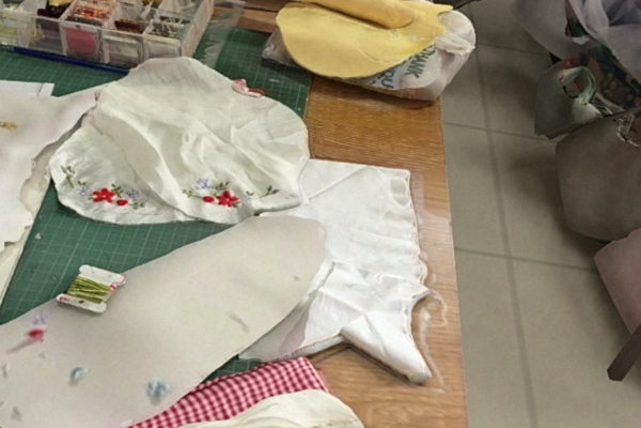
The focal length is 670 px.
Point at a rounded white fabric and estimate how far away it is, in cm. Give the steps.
Pixel: (161, 142)
Edge pixels: (65, 142), (307, 139)
Span in pixels = sqrt((307 - 65)**2 + (142 - 139)**2) = 242 px
Actual span ~ 22.8 cm
Depth = focal length * actual span / span in pixels = 670 * 22.8 / 242 = 63.1 cm
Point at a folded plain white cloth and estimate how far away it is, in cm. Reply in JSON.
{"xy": [354, 289], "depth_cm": 54.6}
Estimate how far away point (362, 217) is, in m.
0.62
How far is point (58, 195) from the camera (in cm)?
57.7
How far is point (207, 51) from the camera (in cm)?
78.2
